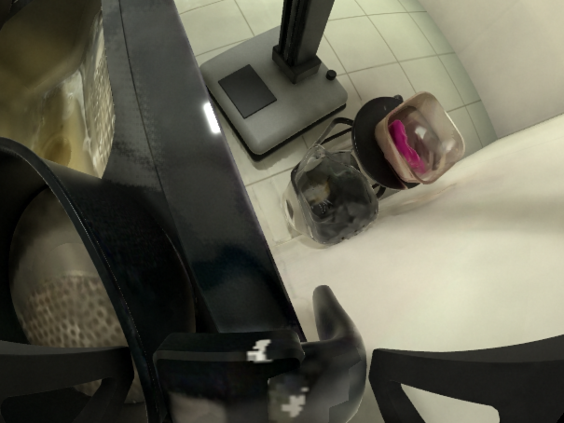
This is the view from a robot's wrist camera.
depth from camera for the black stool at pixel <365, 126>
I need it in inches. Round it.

28 in

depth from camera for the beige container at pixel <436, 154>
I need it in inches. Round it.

27 in

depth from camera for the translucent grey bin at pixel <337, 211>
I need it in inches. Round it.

30 in

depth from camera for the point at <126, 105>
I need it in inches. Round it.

6 in

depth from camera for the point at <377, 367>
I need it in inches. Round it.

3 in

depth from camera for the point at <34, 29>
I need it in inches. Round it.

8 in

